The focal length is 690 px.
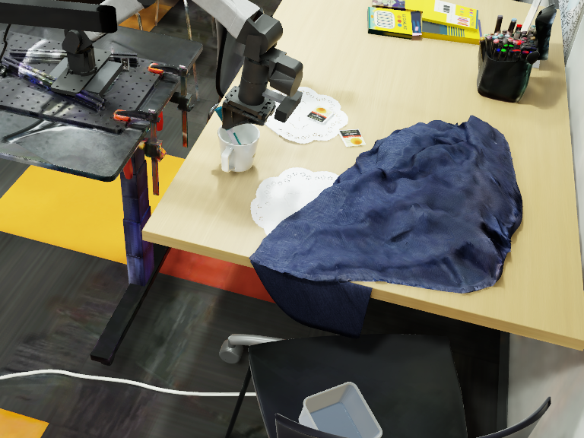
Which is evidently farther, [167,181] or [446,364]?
[167,181]

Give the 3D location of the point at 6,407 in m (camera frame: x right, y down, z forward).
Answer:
(-0.791, 0.521, 1.919)

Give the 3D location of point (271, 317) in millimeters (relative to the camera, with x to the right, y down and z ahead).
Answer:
(-68, 319, 2243)

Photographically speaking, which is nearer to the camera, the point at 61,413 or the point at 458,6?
the point at 61,413

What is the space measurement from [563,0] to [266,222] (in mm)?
1767

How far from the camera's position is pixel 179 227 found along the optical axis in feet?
4.762

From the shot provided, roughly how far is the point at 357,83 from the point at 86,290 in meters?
1.093

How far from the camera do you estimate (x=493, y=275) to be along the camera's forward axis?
4.624ft

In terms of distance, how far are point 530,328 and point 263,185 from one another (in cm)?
64.1

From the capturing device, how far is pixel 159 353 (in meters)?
2.099

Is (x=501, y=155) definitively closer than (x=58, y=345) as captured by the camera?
Yes

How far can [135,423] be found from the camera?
1.922 meters

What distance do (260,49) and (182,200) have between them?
1.226 feet

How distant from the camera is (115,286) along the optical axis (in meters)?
2.275

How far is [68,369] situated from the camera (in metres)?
2.027

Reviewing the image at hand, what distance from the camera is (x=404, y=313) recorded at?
90.95 inches

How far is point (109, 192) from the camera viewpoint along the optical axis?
260.8 cm
